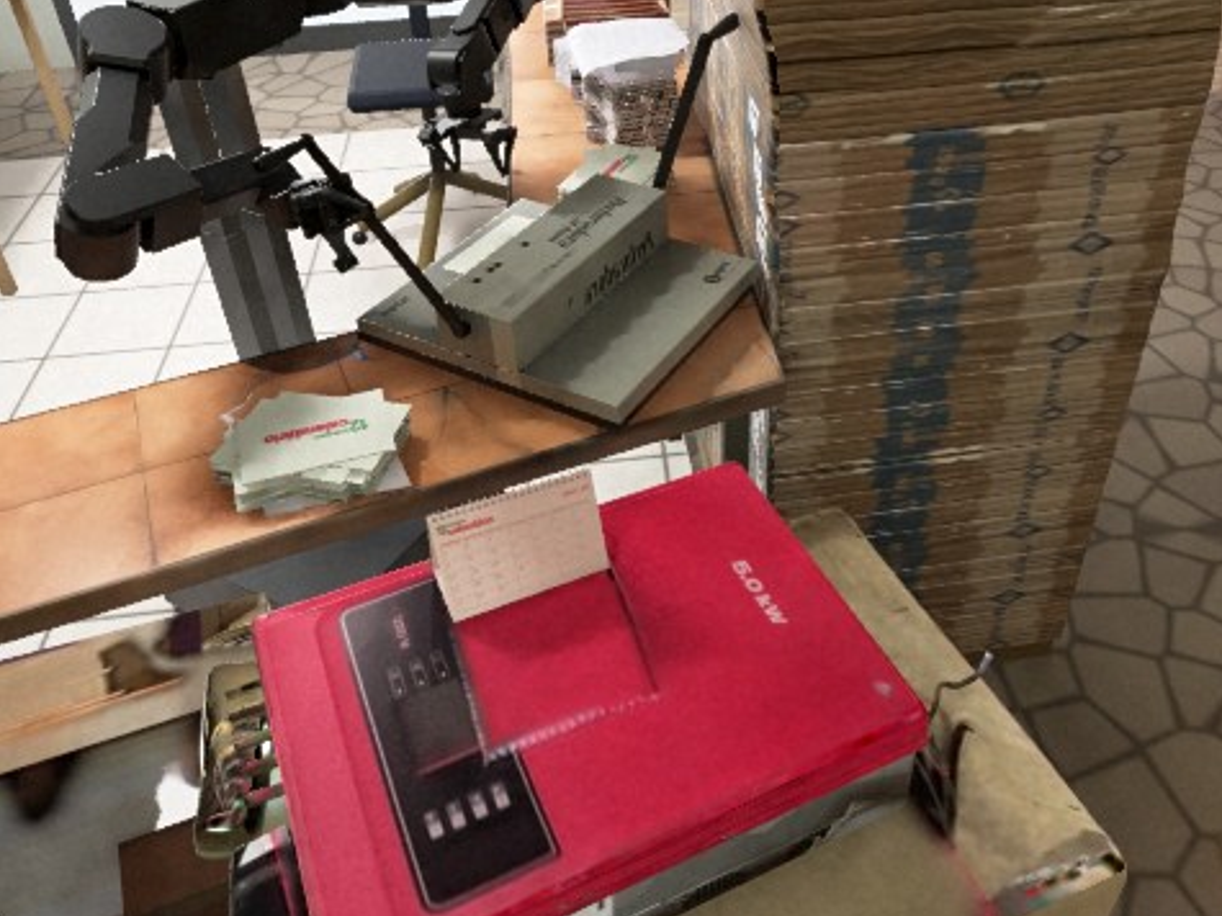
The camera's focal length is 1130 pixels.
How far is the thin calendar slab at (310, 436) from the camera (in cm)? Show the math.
Real span ≈ 19.7 cm
Edge pixels: (239, 453), (388, 418)
Span in pixels = √((388 - 239)² + (453 - 418)²) = 153 px
Depth = focal length × real span / span in pixels = 1130 × 19.7 / 153 = 145.5 cm
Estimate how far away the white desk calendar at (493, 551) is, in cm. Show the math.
Real span ≈ 19.7 cm
Edge pixels: (435, 571), (598, 516)
Span in pixels = √((598 - 435)² + (571 - 516)²) = 172 px
Depth = focal length × real span / span in pixels = 1130 × 19.7 / 172 = 129.4 cm
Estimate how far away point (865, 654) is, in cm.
125.6
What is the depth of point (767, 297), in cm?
183.0
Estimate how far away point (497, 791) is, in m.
1.14
